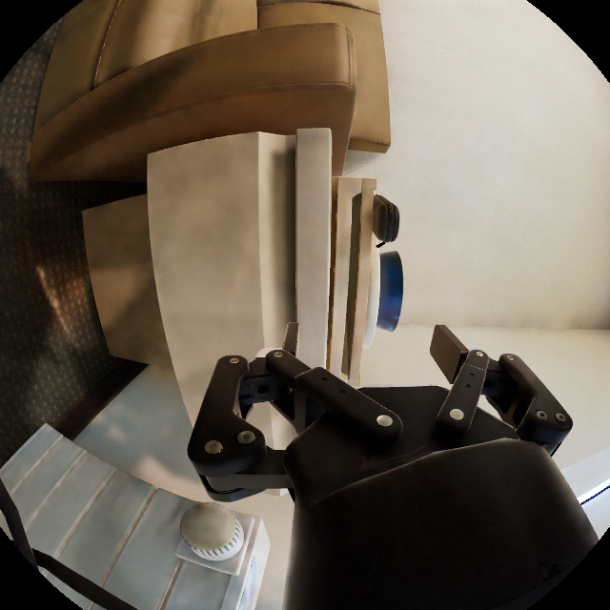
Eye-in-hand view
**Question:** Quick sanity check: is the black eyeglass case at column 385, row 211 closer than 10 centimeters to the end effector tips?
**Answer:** no

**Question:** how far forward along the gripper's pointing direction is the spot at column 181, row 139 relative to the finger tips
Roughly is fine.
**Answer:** 24 centimeters

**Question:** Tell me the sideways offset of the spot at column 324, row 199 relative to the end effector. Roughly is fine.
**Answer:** left by 3 centimeters

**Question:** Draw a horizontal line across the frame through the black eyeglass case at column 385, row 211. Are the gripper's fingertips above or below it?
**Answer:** below

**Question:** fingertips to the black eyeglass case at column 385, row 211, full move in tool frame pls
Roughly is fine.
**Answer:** right by 6 centimeters, then up by 8 centimeters, then forward by 22 centimeters

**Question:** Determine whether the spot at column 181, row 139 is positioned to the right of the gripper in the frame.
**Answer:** no

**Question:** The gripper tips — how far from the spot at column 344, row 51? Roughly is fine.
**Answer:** 29 centimeters

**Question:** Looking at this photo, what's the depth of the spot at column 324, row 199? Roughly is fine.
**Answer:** 15 centimeters

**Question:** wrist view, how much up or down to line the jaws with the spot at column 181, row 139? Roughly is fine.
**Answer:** up by 21 centimeters

